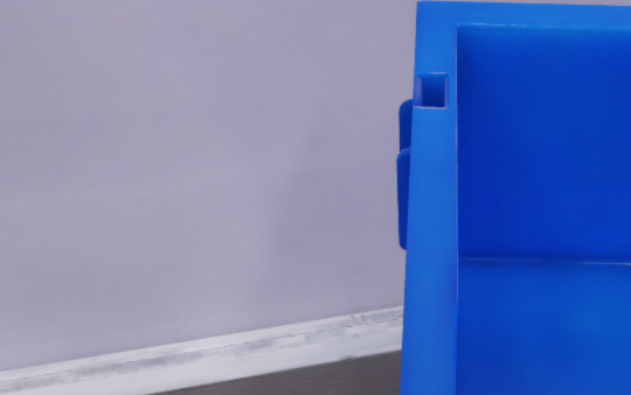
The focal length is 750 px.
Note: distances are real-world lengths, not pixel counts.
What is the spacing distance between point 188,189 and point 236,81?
71 millimetres

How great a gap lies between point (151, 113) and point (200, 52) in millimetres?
40

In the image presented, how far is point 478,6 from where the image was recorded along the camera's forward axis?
0.208 metres

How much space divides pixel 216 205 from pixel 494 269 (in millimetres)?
157

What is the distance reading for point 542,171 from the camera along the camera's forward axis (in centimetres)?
24.3

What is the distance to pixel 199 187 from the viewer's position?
373 mm

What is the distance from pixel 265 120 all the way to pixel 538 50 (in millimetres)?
161

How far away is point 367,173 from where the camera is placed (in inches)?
14.81

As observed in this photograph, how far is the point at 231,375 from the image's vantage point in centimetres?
45.5

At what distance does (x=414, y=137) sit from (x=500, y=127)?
2.46 inches

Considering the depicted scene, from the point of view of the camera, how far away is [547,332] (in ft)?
0.859

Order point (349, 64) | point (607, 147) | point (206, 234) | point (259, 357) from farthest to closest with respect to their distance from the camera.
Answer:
1. point (259, 357)
2. point (206, 234)
3. point (349, 64)
4. point (607, 147)

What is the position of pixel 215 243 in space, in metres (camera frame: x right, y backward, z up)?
(-0.052, -0.406, -0.025)

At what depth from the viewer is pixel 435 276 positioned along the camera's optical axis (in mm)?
154

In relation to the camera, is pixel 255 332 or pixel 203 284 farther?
pixel 255 332

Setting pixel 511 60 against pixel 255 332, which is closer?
pixel 511 60

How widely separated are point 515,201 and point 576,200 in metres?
0.021

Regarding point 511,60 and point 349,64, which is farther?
point 349,64

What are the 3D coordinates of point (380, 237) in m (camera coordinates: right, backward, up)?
(0.036, -0.416, -0.023)

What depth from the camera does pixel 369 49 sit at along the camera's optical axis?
0.319 meters

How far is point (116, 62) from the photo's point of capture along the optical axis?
12.40 inches

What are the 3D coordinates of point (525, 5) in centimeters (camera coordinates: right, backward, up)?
(5.8, -20.6, 5.4)

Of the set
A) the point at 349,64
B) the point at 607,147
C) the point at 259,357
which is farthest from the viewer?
the point at 259,357
